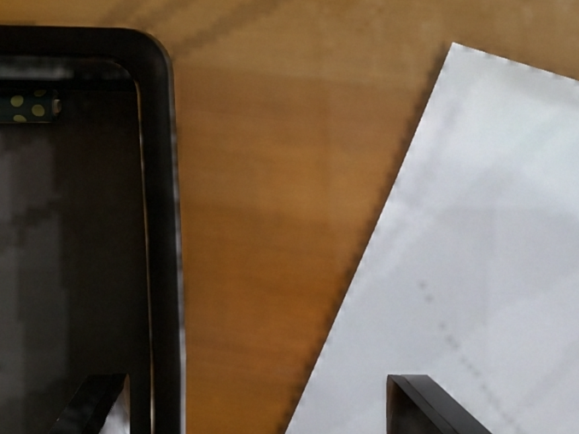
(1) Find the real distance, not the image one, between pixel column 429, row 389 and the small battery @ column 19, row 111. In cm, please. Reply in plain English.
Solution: Straight-line distance, pixel column 429, row 389 to the small battery @ column 19, row 111: 15 cm.
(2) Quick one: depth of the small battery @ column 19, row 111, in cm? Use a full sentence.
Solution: Seen from the camera, the small battery @ column 19, row 111 lies at a depth of 20 cm.
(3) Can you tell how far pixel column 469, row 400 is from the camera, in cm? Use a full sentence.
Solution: The camera sees pixel column 469, row 400 at a depth of 24 cm.
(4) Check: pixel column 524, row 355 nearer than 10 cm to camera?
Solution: No
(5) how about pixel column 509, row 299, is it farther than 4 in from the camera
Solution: Yes
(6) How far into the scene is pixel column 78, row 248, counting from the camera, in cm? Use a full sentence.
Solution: Along the camera's viewing axis, pixel column 78, row 248 is 22 cm out.
